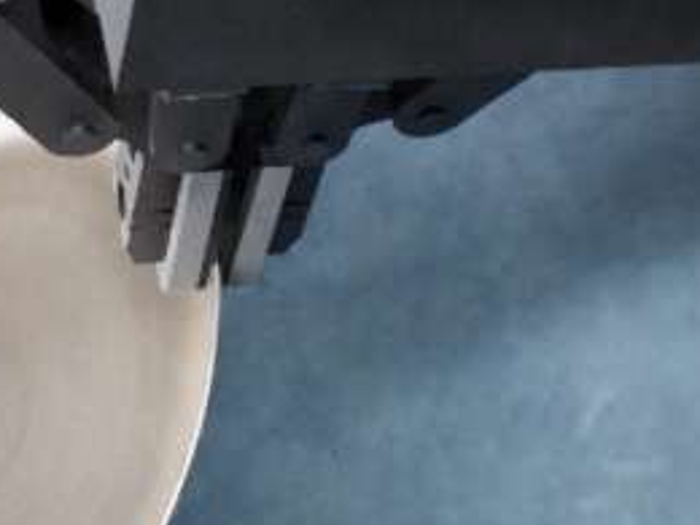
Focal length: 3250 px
How far is point column 238, row 6 from point column 192, row 192?
a: 11.2 inches
b: 21.0 inches
c: 6.0 inches
c
Give the depth of point column 14, row 71 relative to the camera.
a: 88.1 inches
b: 40.4 inches
c: 8.5 inches
d: 18.6 inches
d
How far is point column 1, row 141 from me, looking through this camera?
a: 42.5 inches
b: 142.1 inches
c: 23.3 inches
d: 77.8 inches
c
Q: distance between point column 14, row 71 and point column 98, row 165?
a: 4.0 inches
b: 0.4 inches
c: 1.9 inches
d: 0.9 inches
a
Point column 98, row 165 and point column 200, row 63: which one is nearer to the camera?
a: point column 200, row 63
b: point column 98, row 165
a
Out of point column 319, row 63 and point column 192, row 192, which one is the farther away?
a: point column 319, row 63
b: point column 192, row 192
b
What distance is point column 238, row 6 from the camera at?
a: 1.7 inches
b: 7.0 inches
c: 3.5 inches
d: 14.2 inches
d
Using depth, how far is point column 1, row 141 from point column 200, row 63?
a: 1.9 inches
b: 9.0 inches
c: 3.2 inches
d: 5.4 inches
b
